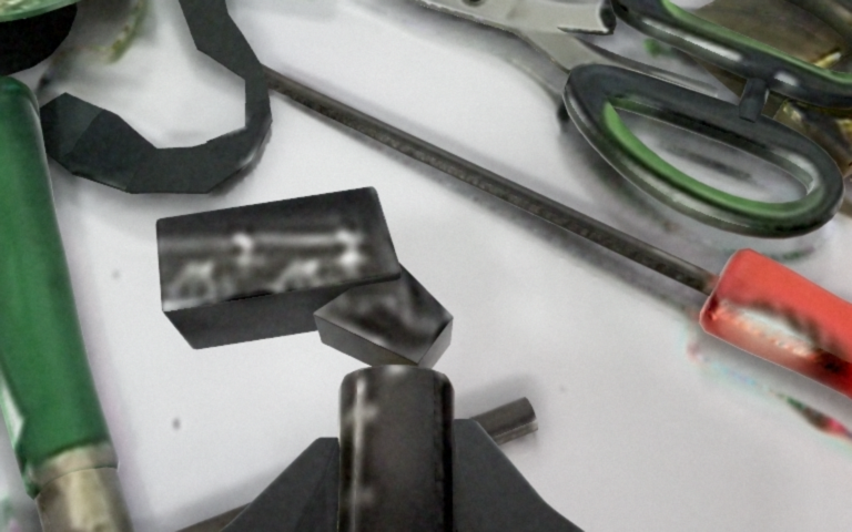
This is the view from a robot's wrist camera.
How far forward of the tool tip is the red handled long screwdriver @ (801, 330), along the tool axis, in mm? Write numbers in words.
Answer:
Seventy-six millimetres.
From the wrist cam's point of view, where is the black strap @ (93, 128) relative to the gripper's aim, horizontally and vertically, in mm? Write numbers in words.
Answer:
Left by eighty-two millimetres, then up by six millimetres.
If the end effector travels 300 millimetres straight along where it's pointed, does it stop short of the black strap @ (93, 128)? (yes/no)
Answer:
No.
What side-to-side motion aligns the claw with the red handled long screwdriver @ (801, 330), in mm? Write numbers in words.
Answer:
Right by eighty-seven millimetres.
